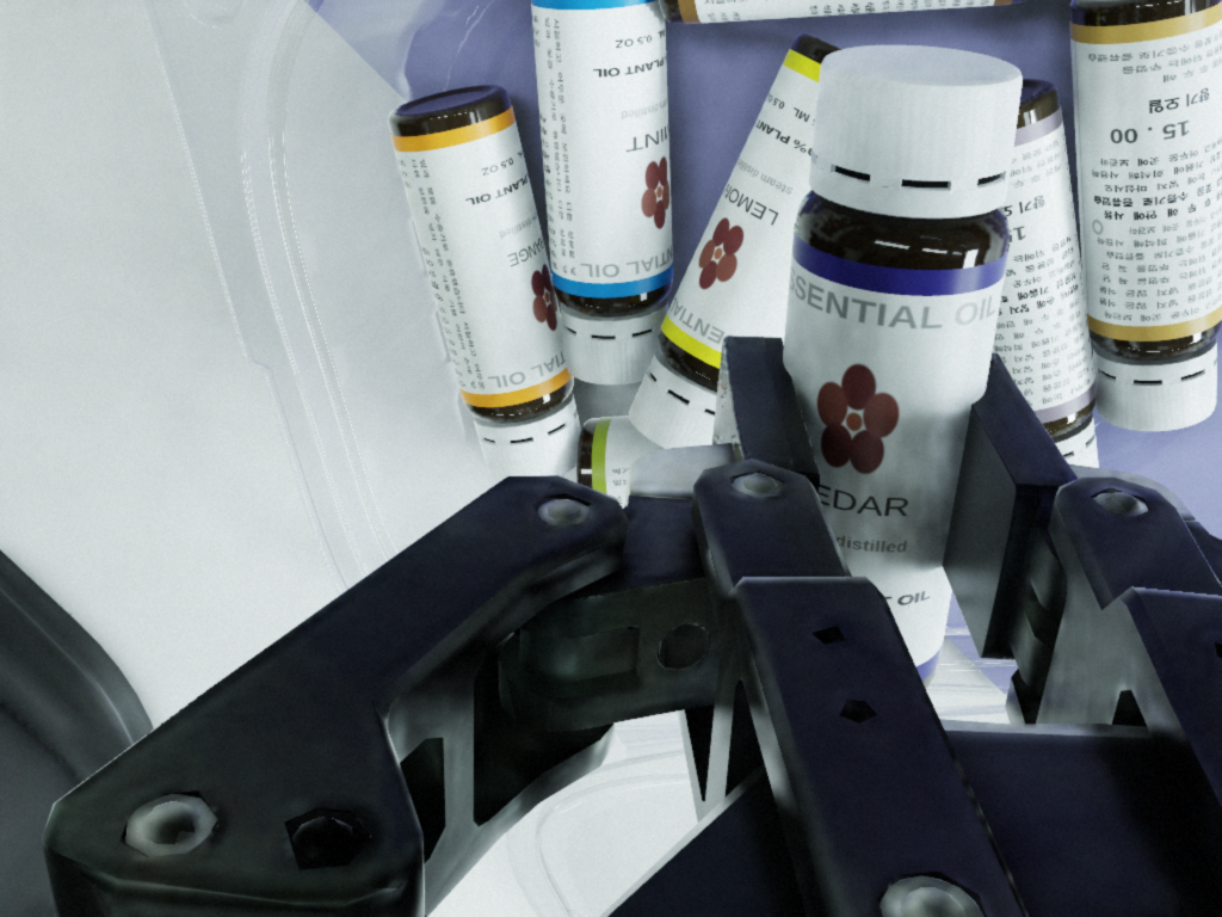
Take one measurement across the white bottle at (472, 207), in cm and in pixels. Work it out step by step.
Real span ≈ 6.6 cm
Opposite edges: (443, 91), (526, 420)
Apparent span = √((526 − 443)² + (420 − 91)²) = 339 px
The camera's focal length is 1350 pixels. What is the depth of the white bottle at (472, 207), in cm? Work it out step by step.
Distance from the camera = focal length × real span / apparent span = 1350 × 6.6 / 339 = 26.3 cm
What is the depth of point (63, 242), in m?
0.30
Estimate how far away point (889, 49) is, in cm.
15.0
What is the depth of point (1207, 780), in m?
0.09
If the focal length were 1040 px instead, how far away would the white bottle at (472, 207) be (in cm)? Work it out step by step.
Distance from the camera = focal length × real span / apparent span = 1040 × 6.6 / 339 = 20.2 cm
